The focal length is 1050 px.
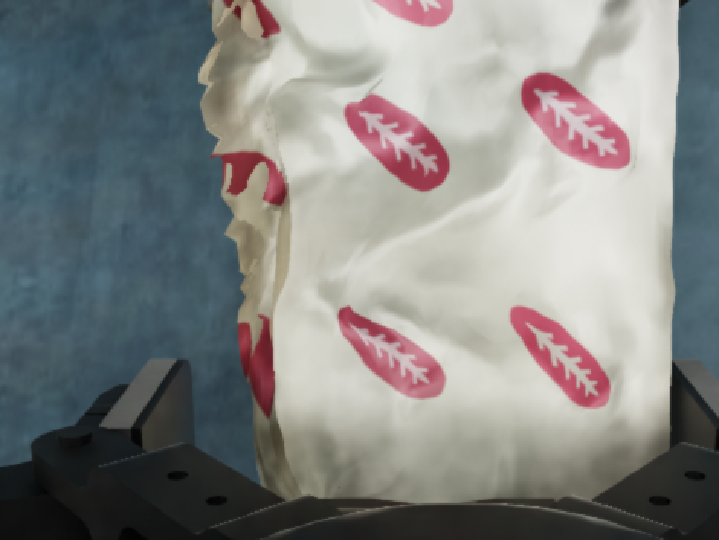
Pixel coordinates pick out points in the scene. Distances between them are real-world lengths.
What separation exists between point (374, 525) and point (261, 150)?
0.422 ft

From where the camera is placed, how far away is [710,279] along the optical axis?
0.896ft

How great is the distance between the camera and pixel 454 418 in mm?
180

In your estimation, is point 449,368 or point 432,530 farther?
point 449,368

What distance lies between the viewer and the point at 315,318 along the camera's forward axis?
186 mm

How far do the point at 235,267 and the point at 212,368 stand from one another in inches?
1.15

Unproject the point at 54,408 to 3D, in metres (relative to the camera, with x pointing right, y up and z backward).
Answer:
(-0.089, -0.040, -0.307)

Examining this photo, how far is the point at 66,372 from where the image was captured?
1.007ft

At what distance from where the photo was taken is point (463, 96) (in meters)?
0.181

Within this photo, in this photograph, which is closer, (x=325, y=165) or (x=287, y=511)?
(x=287, y=511)

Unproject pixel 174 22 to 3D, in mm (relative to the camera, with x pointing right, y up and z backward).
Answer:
(-53, 71, -305)

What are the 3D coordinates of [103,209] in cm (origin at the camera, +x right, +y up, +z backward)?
(-7.4, 1.7, -30.7)

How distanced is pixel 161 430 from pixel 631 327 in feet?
0.261

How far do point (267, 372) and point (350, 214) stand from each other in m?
0.033

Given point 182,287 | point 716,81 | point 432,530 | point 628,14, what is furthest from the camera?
point 182,287

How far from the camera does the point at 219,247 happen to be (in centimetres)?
29.9

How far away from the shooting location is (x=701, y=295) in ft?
0.897

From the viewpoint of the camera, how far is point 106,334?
0.305 meters

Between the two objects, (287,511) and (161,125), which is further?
(161,125)

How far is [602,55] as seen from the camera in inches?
6.79

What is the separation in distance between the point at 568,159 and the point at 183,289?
154 millimetres

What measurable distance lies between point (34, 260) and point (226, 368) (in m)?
0.066

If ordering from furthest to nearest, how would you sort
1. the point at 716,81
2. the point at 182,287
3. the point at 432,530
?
1. the point at 182,287
2. the point at 716,81
3. the point at 432,530
